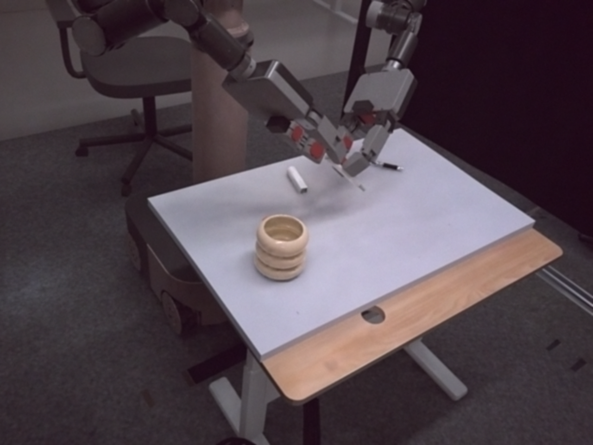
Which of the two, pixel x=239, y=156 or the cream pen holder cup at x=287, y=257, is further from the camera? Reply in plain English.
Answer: Probably pixel x=239, y=156.
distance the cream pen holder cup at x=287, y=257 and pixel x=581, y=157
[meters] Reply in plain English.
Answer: ~1.75m
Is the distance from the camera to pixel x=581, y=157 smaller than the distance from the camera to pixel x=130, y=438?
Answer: no
